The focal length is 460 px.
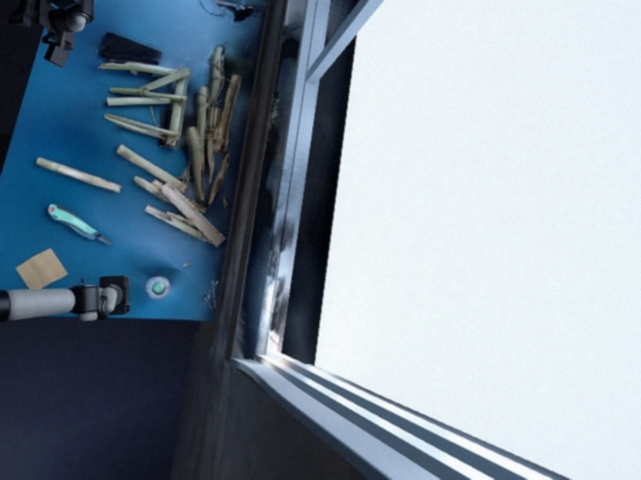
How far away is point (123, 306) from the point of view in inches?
47.05

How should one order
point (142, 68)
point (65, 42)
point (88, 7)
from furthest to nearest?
point (142, 68) → point (65, 42) → point (88, 7)

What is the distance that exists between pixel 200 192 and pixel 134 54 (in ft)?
1.53

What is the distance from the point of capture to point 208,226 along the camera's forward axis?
4.627ft

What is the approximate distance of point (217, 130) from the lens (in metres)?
1.42

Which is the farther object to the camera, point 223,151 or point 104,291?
point 223,151

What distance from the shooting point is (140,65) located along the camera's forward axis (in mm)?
1377

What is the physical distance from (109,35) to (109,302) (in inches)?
32.70

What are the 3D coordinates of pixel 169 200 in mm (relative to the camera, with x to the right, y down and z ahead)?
(-454, -119, 1382)

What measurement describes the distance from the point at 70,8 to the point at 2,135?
3.159ft

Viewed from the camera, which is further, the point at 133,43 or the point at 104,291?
the point at 133,43

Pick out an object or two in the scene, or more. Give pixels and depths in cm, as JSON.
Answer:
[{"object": "split bamboo cane", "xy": [176, 222], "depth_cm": 137.9}, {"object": "thin beige sheet", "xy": [35, 272], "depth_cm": 125.6}, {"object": "black phone", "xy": [143, 53], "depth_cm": 141.2}, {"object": "short bamboo cane", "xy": [140, 182], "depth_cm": 135.1}, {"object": "green utility knife", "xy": [58, 215], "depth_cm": 127.5}]

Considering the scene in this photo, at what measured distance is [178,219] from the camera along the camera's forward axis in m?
1.40

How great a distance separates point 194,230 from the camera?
1.40m

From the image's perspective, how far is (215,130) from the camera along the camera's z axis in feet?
4.67

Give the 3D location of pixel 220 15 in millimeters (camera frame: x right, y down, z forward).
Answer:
(-331, -746, 1524)

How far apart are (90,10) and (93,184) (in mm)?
466

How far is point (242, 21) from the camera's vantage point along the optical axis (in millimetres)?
1538
